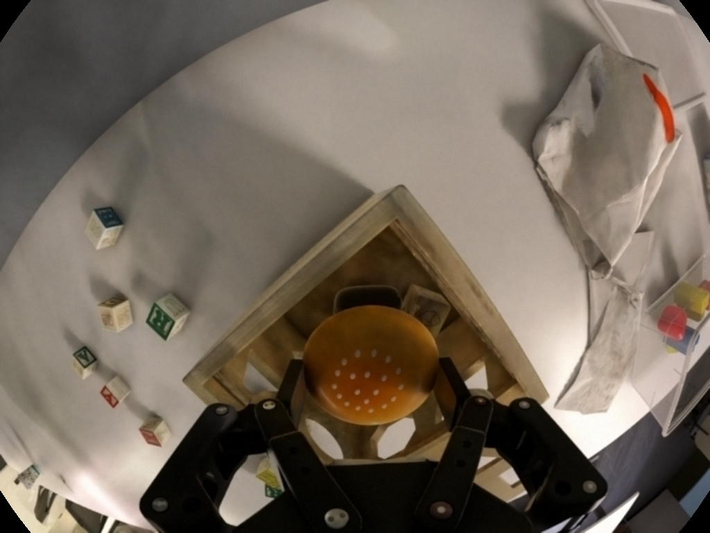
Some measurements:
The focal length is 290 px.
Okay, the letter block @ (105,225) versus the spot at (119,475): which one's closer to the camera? letter block @ (105,225)
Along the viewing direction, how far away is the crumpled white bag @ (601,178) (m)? 0.199
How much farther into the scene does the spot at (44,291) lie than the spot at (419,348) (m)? 0.132
